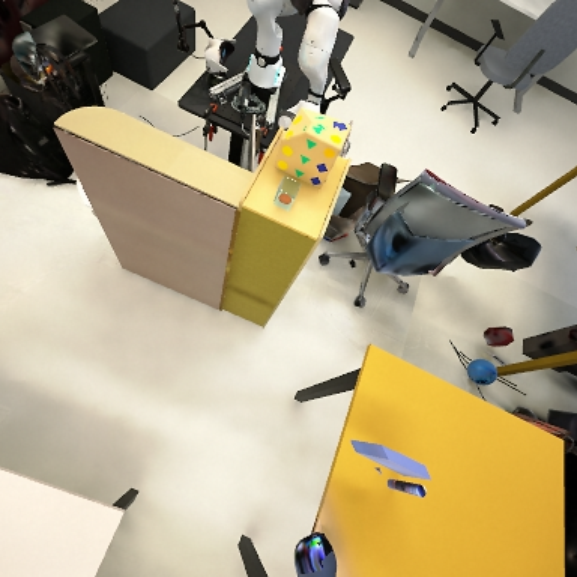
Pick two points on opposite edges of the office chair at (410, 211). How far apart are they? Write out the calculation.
True size ≈ 66.6 cm
Endpoints: (384, 162), (441, 270)
Apparent size = √((441 − 384)² + (270 − 162)²) = 122 px
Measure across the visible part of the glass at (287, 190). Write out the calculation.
True size ≈ 9.2 cm
Endpoints: (280, 207), (292, 179)
Apparent size = √((292 − 280)² + (207 − 179)²) = 30 px
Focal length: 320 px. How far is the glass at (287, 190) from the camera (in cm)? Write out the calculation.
Distance from the camera = focal length × true size ÷ apparent size = 320 × 9.2 ÷ 30 = 98.1 cm
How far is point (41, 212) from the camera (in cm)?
189.1
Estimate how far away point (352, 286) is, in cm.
216.9
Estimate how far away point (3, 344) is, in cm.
158.7
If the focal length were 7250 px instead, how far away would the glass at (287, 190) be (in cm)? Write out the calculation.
Distance from the camera = focal length × true size ÷ apparent size = 7250 × 9.2 ÷ 30 = 2223.3 cm
